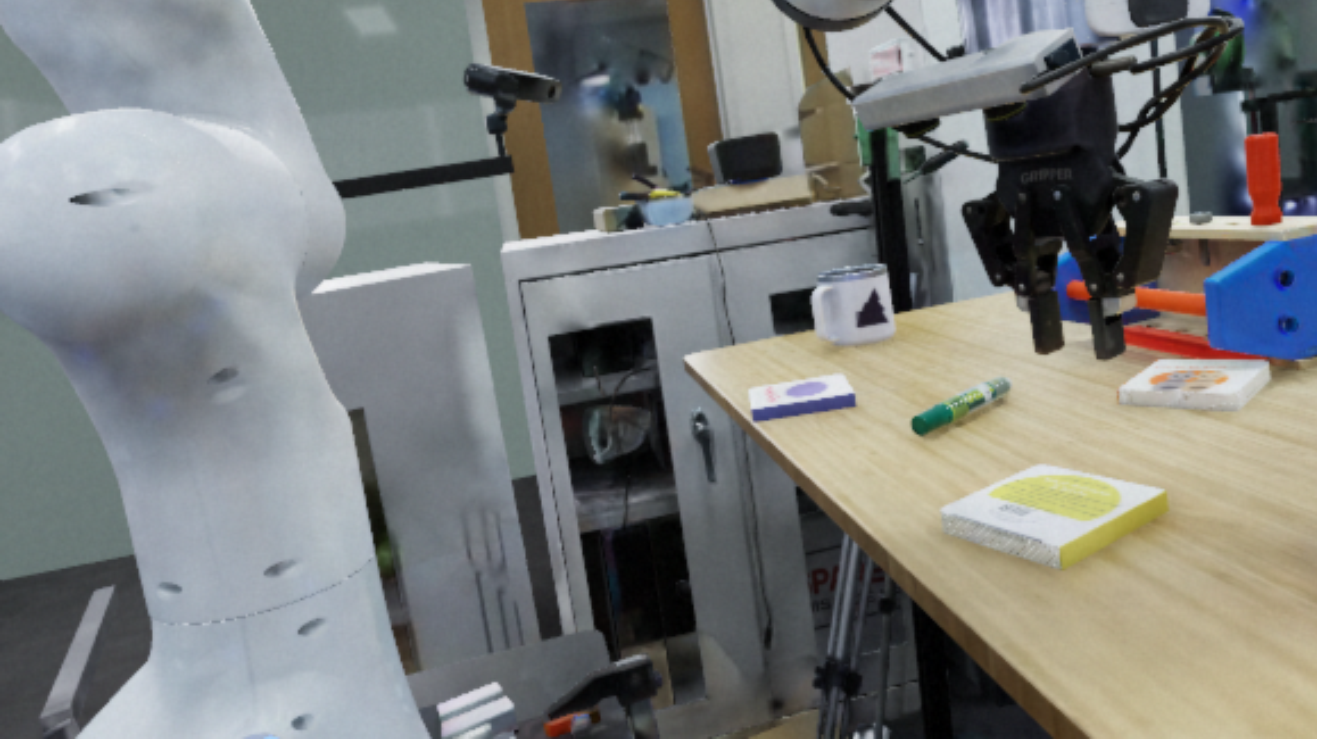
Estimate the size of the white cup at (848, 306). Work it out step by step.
True size: about 10.3 cm
Edges: (812, 312), (891, 301)
Size in the image = sqrt((891 - 812)^2 + (312 - 301)^2) = 80 px
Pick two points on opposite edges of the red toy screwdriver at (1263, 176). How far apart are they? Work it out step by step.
True size: about 7.8 cm
Edges: (1260, 134), (1267, 224)
Size in the image = sqrt((1267 - 1260)^2 + (224 - 134)^2) = 90 px
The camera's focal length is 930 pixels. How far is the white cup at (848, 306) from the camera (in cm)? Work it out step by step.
Distance from the camera = focal length * true size / size in the image = 930 * 10.3 / 80 = 119.7 cm
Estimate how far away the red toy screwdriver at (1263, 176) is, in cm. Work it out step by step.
Distance from the camera = focal length * true size / size in the image = 930 * 7.8 / 90 = 80.6 cm
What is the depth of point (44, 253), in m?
0.359
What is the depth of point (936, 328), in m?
1.191
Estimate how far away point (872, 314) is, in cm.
113.8
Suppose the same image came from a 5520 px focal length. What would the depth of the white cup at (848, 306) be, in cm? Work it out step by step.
Distance from the camera = focal length * true size / size in the image = 5520 * 10.3 / 80 = 710.7 cm
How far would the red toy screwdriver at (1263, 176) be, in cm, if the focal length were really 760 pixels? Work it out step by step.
Distance from the camera = focal length * true size / size in the image = 760 * 7.8 / 90 = 65.9 cm
